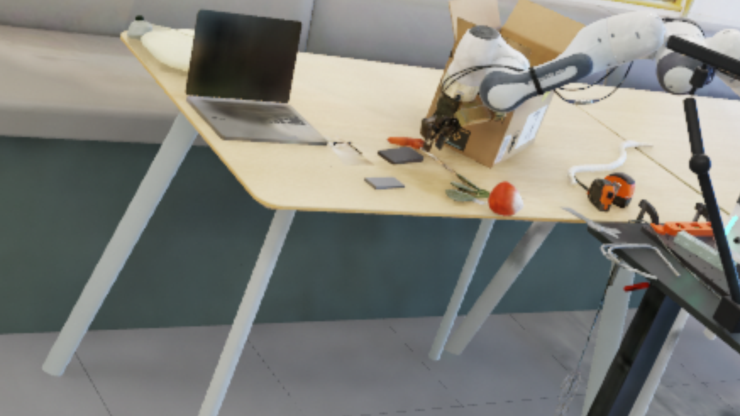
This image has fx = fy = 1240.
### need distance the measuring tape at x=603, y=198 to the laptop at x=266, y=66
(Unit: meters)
0.90 m

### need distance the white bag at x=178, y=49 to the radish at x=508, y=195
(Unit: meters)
0.89 m

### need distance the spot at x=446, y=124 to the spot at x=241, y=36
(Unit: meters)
0.54 m

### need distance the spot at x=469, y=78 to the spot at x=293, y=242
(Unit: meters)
1.32 m

